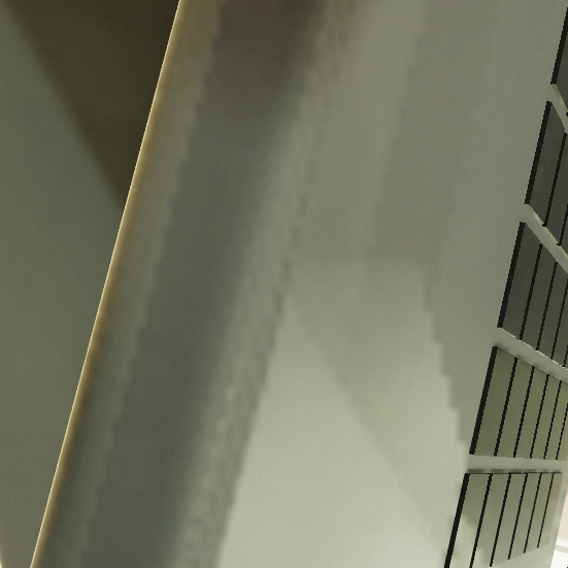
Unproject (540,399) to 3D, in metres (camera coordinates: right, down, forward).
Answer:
(0.047, 0.021, 0.235)

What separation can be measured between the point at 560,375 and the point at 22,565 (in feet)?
0.385

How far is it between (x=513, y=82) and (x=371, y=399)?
0.055m

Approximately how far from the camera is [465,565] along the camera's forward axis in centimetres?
19.6

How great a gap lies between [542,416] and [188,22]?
0.157m

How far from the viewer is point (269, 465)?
107 millimetres

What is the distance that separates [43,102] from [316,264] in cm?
9.7

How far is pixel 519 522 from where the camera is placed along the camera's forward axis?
239 mm

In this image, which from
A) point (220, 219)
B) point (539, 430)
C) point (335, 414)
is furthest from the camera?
point (539, 430)

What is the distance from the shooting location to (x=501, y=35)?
153 millimetres

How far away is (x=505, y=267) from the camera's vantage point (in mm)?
184

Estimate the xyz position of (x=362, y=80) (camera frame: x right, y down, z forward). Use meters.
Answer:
(0.007, -0.018, 0.109)

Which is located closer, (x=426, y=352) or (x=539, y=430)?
(x=426, y=352)

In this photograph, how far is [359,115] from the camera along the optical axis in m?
0.110

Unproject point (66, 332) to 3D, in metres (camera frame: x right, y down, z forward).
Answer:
(-0.038, 0.008, 0.221)

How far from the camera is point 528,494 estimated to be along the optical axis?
24.3cm

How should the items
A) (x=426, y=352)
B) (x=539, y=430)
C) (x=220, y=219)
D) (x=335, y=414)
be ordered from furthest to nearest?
1. (x=539, y=430)
2. (x=426, y=352)
3. (x=335, y=414)
4. (x=220, y=219)

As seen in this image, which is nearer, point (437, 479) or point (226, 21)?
point (226, 21)

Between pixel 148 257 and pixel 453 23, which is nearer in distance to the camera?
pixel 148 257

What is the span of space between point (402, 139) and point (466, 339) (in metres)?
0.052

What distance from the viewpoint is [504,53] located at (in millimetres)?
157

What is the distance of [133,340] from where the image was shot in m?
0.100

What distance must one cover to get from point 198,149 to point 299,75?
1.0 cm
